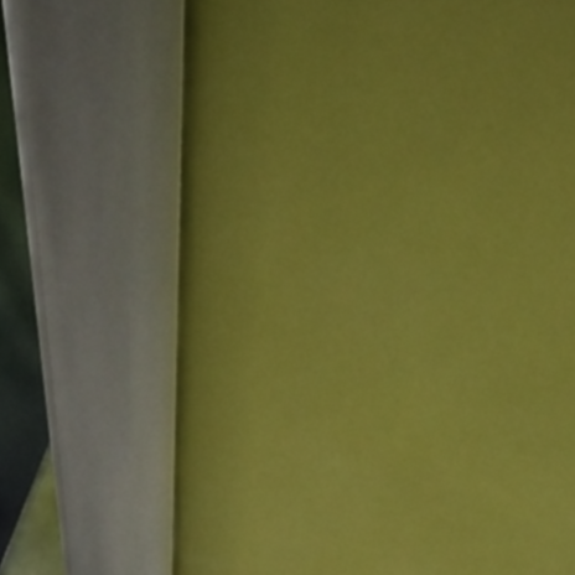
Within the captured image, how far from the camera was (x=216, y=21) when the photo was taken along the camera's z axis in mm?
148

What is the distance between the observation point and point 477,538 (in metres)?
0.220

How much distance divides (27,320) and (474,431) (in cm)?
26.6

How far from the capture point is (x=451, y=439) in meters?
0.200

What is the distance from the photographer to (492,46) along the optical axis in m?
0.142

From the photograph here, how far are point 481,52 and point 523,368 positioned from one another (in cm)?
5.5

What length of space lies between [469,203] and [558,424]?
0.045 meters

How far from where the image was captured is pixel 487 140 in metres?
0.152

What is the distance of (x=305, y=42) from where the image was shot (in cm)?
14.7

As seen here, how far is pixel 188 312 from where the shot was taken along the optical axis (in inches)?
7.49

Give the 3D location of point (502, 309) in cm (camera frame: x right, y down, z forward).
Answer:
(2.7, 0.3, 17.4)

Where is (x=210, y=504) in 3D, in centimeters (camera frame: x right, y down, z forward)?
(-1.3, 3.6, 23.1)

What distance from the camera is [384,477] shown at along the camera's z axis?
0.212 meters

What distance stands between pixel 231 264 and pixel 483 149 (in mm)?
41

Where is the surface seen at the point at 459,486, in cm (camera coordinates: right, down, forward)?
(2.6, 3.0, 20.9)

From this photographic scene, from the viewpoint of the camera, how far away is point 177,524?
0.239 meters
